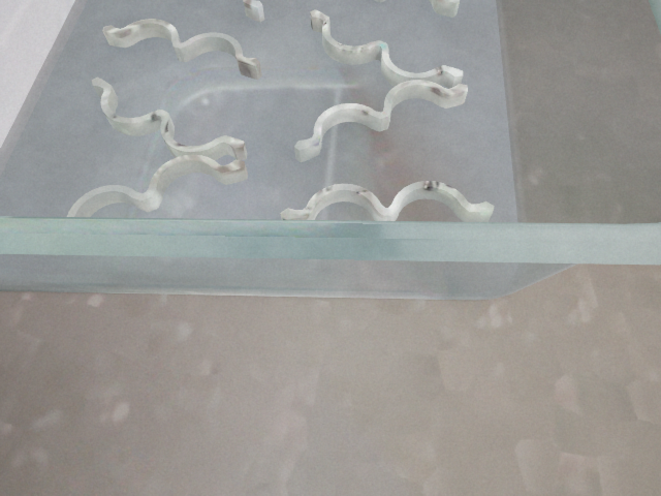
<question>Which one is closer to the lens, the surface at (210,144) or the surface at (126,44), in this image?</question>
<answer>the surface at (210,144)</answer>
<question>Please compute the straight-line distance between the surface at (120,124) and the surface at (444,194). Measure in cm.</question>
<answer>13.4 centimeters</answer>
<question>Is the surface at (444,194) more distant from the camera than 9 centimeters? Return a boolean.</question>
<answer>true</answer>
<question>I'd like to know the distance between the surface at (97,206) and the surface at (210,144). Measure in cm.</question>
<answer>4.9 centimeters</answer>
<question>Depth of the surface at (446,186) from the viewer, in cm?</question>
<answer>18.9 centimeters</answer>
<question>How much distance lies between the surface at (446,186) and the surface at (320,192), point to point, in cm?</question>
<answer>4.7 centimeters</answer>
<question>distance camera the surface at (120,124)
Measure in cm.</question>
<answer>20.9 centimeters</answer>
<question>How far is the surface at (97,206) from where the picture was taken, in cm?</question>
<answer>19.5 centimeters</answer>
